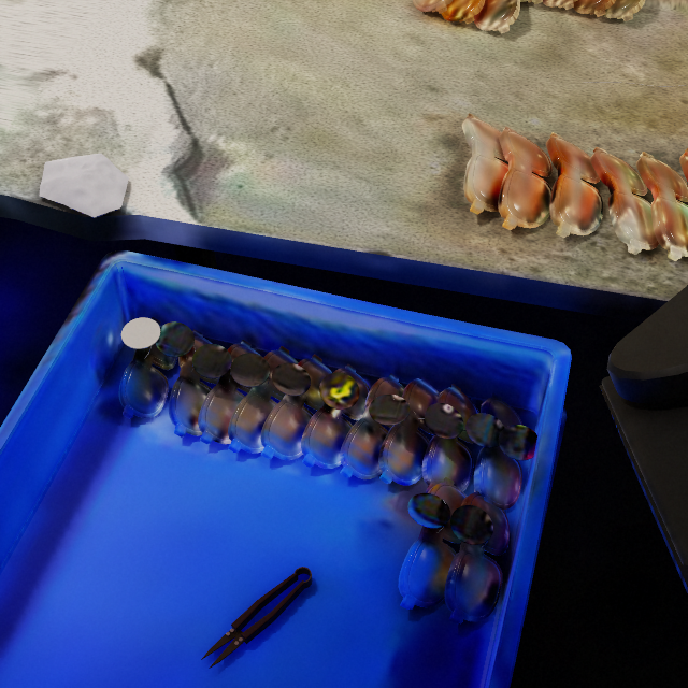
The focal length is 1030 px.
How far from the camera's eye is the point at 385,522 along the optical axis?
2.745 feet

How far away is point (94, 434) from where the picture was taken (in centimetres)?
90.1

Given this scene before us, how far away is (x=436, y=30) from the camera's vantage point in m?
1.079

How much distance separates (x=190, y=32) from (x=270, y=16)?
0.087 meters

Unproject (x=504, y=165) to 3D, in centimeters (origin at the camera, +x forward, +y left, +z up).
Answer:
(92.2, -14.3, 16.0)

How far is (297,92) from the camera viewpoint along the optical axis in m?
1.019

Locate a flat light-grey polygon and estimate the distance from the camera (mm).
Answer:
(87, 186), 917 mm

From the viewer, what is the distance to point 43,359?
0.849 metres

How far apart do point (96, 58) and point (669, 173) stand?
58.2cm

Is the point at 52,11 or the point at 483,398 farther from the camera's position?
the point at 52,11

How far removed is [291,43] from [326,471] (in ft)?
1.532

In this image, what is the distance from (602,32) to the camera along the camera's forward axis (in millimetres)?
1068

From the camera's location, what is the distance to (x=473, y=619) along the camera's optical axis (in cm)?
77.5

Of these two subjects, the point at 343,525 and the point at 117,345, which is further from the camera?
the point at 117,345

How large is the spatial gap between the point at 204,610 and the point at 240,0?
66.7 cm

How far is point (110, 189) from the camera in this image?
0.921 m

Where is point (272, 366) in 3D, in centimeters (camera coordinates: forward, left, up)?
(91.5, 6.3, -2.0)

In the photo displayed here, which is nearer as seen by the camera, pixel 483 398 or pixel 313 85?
pixel 483 398
